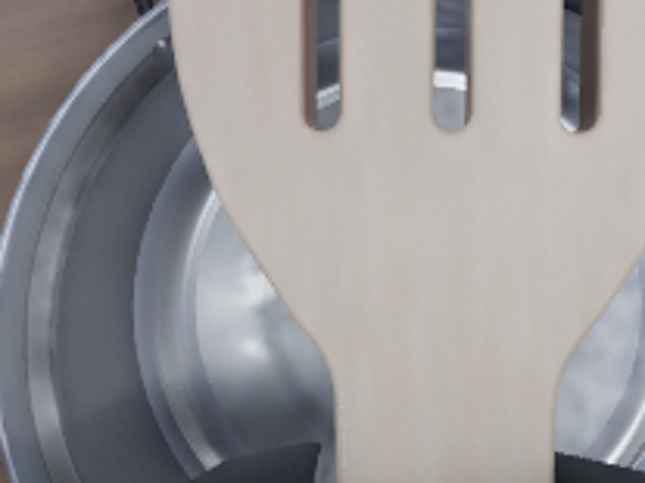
Which is the more distant of the spot at (363,157) and the spot at (95,297)?
I'd go with the spot at (95,297).
The wooden spatula at (490,291) is how far from the camera? (in metres)
0.053 m or so.
Measure the spot at (450,91) to the wooden spatula at (490,291), straight line. (in metres)
Somewhere around 0.060 m.
Depth to the spot at (216,456), please. (in metres)
It's roughly 0.117 m from the lens.
Check which of the spot at (182,334) and the spot at (415,95) is farther from the camera.
The spot at (182,334) is the farther one.
